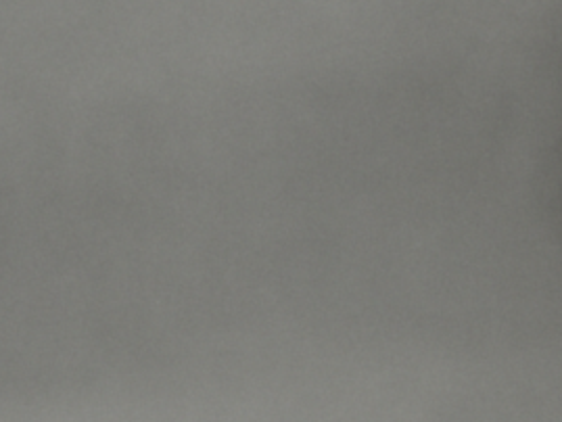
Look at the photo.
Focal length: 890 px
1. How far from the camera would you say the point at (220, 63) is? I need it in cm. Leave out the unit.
30.6
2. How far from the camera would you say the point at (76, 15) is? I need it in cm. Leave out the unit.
30.3
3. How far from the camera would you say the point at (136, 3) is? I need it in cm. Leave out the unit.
30.5
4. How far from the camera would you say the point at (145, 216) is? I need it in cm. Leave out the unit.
29.7
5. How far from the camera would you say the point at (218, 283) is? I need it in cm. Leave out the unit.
29.7
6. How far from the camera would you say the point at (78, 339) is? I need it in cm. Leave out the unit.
29.1
